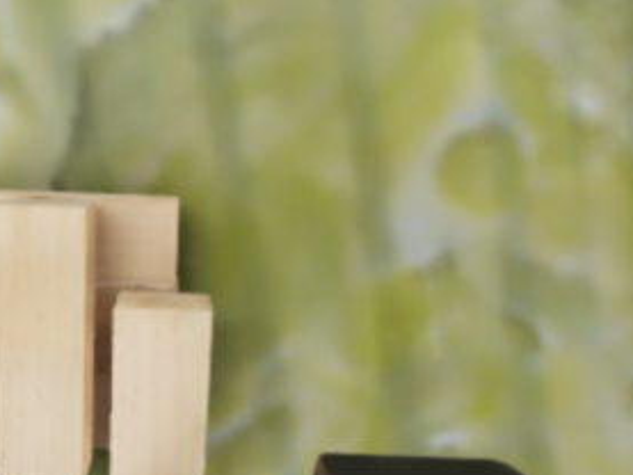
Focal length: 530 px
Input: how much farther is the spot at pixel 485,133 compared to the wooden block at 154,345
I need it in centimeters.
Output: 5.0 centimetres
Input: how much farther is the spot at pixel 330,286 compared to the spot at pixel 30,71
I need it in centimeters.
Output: 3.5 centimetres
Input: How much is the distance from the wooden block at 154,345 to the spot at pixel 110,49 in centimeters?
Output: 8.4 centimetres
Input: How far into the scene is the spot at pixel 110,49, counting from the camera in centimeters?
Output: 13.9 centimetres
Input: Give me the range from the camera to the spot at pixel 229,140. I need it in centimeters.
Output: 15.3 centimetres
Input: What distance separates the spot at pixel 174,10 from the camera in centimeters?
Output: 14.3 centimetres
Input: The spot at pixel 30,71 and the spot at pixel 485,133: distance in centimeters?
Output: 13.3 centimetres
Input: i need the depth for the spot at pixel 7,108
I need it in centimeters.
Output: 13.4 centimetres
